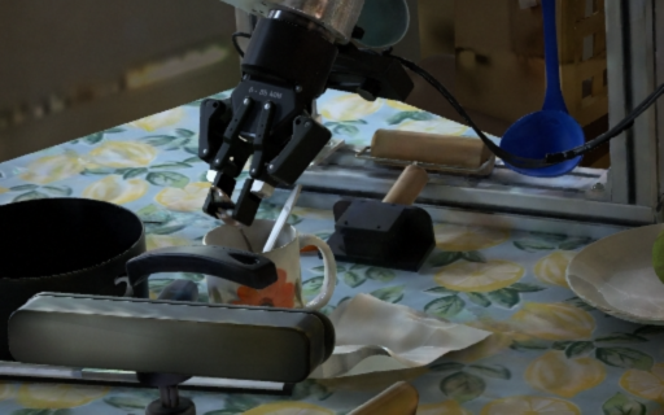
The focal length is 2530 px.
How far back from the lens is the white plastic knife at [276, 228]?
Around 2.21 m
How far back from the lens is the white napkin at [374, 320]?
Around 2.21 m
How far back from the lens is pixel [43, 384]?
Around 2.17 m
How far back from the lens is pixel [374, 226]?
Around 2.33 m
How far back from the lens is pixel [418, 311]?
Around 2.24 m
